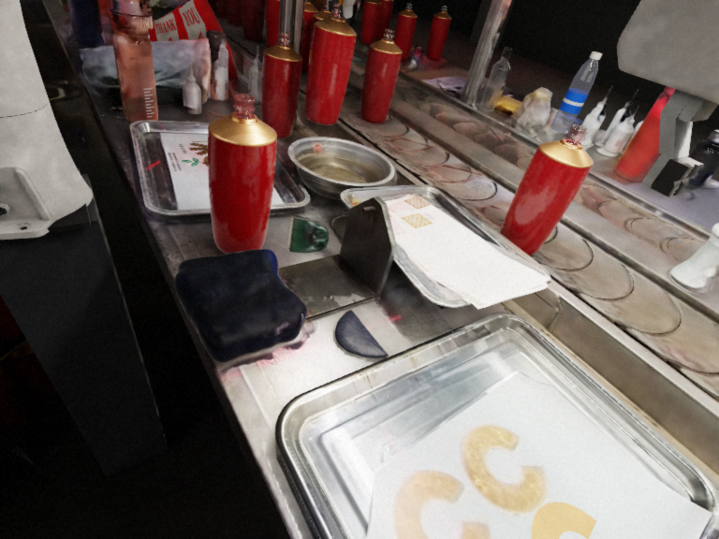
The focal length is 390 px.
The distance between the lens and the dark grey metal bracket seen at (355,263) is fifty-six centimetres.
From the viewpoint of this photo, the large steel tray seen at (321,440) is thirty-seven centimetres away.
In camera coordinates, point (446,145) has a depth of ninety-seven centimetres.
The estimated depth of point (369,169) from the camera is eighty-two centimetres.
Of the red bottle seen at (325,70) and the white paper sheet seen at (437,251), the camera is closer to the white paper sheet.
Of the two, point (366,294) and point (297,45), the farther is point (297,45).
